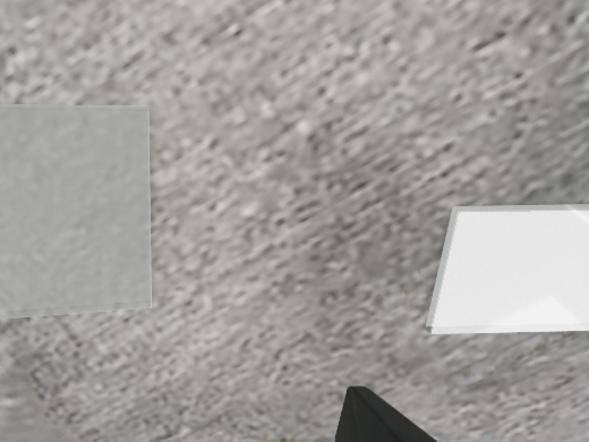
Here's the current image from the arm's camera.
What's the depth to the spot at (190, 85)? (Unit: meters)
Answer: I'd estimate 0.127 m.
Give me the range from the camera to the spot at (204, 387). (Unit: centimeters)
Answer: Depth: 16.7 cm.
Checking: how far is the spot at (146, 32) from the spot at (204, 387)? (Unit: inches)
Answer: They're about 3.7 in apart.
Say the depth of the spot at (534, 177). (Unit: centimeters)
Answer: 15.9 cm, roughly.
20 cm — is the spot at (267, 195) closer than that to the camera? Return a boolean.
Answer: true
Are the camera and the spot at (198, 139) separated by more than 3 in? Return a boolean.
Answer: true
